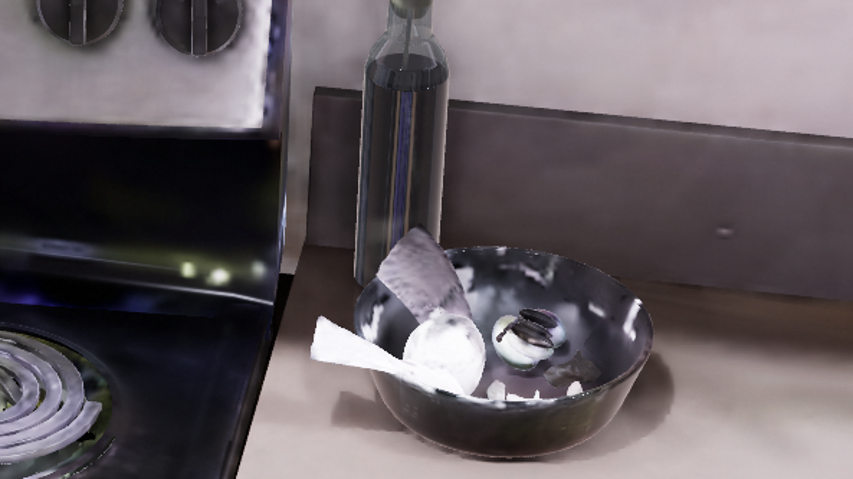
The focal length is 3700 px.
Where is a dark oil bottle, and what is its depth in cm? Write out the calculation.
Position in the image: (390, 101)
Edges: (363, 86), (448, 91)
Span in the image = sqrt((448 - 363)^2 + (91 - 86)^2) = 85 px
Real span: about 5.1 cm
Distance from the camera = focal length * real span / span in the image = 3700 * 5.1 / 85 = 222.0 cm
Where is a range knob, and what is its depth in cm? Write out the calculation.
Position in the image: (203, 15)
Edges: (155, 11), (241, 11)
Span in the image = 241 - 155 = 86 px
Real span: about 5.1 cm
Distance from the camera = focal length * real span / span in the image = 3700 * 5.1 / 86 = 219.4 cm
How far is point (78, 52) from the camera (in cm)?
219.7
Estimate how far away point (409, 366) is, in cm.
213.3
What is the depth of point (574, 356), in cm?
216.3
